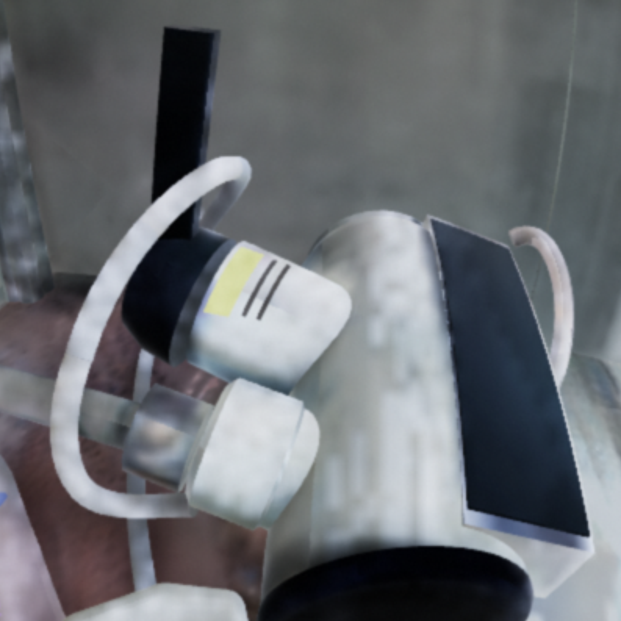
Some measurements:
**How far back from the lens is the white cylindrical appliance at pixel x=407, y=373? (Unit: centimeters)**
13.3 centimeters

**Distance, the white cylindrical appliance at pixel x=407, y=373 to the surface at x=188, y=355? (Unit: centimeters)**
6.5 centimeters

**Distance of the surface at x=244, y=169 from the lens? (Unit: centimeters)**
15.7 centimeters

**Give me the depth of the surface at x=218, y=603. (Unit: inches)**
4.1 inches

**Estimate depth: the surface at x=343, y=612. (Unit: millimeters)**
103 millimeters

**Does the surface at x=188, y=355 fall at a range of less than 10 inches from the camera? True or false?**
true

